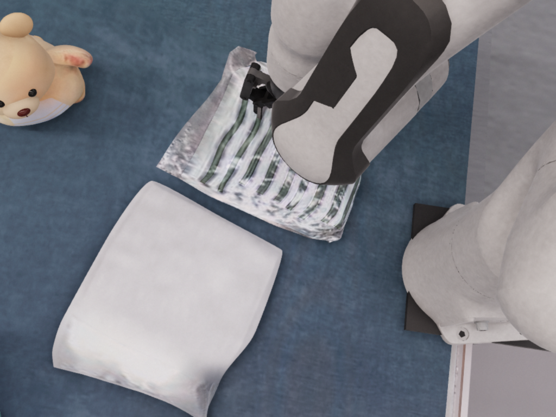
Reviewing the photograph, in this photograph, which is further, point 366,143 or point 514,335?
point 514,335

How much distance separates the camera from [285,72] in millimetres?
604

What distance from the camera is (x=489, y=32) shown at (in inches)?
69.67

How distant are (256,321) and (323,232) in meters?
0.145

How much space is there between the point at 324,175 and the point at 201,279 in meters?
0.289

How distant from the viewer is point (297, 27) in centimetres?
52.4

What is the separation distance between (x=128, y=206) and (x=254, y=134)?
193mm

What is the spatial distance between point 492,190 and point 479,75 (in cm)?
35.4

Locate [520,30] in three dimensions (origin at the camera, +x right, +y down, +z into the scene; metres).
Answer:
(0.731, -0.538, 1.779)

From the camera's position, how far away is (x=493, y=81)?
172.3 centimetres

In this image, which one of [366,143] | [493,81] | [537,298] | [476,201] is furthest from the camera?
[493,81]

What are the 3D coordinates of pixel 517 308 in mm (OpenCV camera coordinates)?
(172, 72, 424)

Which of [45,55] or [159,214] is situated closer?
[45,55]

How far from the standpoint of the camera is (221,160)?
2.575 feet

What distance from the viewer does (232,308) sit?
727mm

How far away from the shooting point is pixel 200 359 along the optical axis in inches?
27.83

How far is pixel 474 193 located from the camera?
1.621 meters
